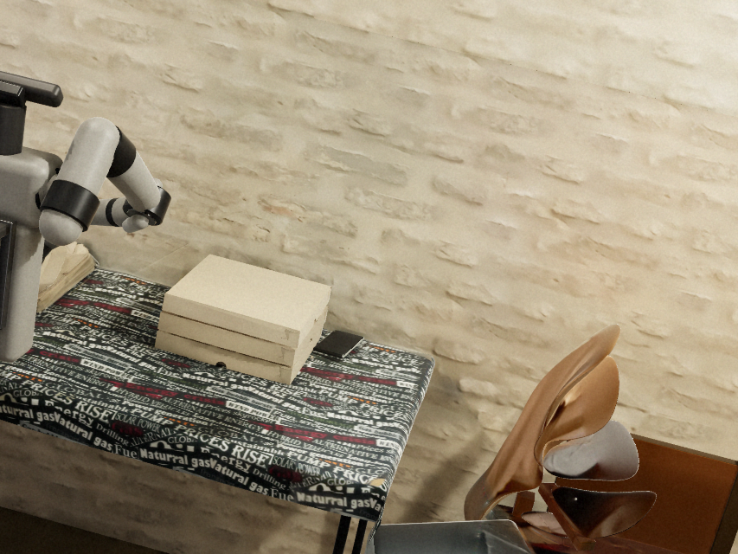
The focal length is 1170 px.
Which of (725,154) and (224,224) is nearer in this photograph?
(725,154)

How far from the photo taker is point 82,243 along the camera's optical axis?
3.19m

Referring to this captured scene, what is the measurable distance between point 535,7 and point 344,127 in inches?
22.10

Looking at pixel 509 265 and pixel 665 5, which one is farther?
pixel 509 265

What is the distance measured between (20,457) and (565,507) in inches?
64.45

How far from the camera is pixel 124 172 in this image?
89.35 inches

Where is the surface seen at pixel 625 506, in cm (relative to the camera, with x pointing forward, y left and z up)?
(261.9, -57.9, -51.7)

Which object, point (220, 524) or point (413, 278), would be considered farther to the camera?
point (220, 524)

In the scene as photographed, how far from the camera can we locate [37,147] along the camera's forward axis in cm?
312.8

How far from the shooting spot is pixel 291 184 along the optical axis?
303.7 centimetres

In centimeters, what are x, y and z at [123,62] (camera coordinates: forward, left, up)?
(301.9, 63.4, 55.2)

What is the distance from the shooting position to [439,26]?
285.1cm

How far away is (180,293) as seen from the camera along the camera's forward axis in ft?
9.09

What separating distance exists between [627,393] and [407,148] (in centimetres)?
86.1

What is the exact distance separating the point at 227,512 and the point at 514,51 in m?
1.53

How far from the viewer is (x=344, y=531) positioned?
8.367ft

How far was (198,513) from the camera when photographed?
337.5 cm

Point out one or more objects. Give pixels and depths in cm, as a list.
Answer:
- brown curved panels [579, 386]: 272.9 cm
- black rectangular slab [335, 346]: 299.5 cm
